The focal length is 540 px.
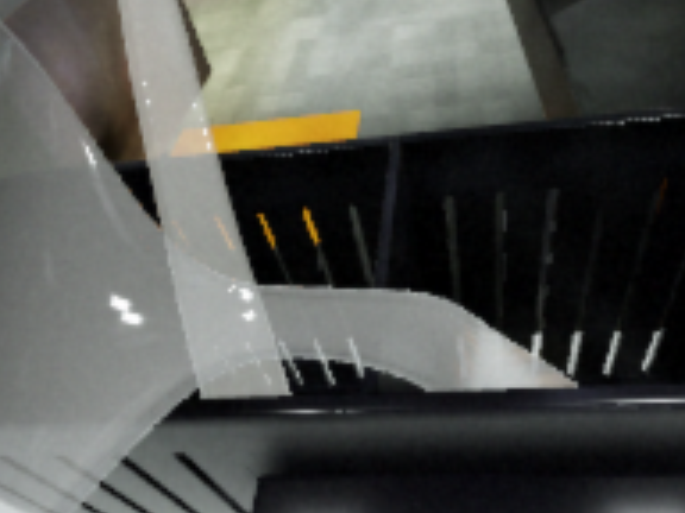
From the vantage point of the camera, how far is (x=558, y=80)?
0.865ft

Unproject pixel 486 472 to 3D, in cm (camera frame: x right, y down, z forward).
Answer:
(2.4, 3.5, 7.7)

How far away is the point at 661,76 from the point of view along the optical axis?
23.4cm

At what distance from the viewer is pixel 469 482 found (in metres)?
0.077

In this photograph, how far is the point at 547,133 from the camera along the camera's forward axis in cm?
10.1

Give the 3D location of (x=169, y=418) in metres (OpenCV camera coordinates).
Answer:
(-0.022, 0.023, 0.073)

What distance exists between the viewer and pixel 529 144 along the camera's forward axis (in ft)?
0.338

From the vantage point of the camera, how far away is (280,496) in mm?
83

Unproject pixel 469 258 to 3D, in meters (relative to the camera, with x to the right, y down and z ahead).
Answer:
(0.032, 0.002, 0.125)

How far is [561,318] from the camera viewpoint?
0.134m

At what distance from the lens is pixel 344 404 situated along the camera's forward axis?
0.221 feet

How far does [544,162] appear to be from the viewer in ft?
0.344
